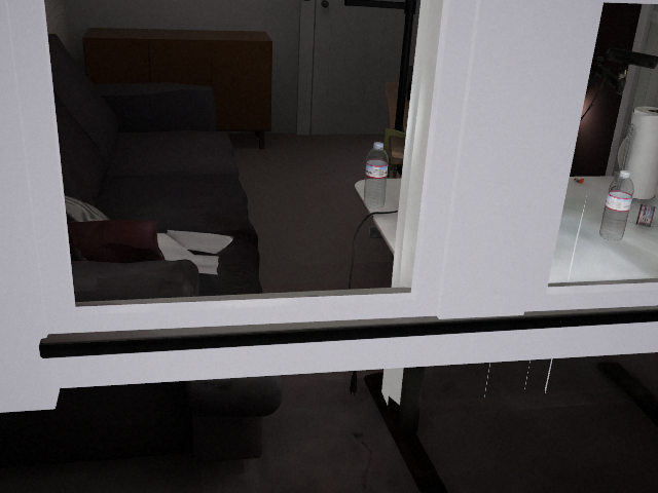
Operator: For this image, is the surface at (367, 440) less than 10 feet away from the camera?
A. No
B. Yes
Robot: B. Yes
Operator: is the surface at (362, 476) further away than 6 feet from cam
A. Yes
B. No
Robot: A. Yes
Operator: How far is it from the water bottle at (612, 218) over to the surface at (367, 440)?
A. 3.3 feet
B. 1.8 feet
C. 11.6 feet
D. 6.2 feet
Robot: A. 3.3 feet
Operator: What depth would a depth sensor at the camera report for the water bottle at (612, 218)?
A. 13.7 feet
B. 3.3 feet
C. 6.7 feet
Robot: C. 6.7 feet
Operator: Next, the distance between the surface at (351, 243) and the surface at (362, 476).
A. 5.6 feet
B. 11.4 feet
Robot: A. 5.6 feet
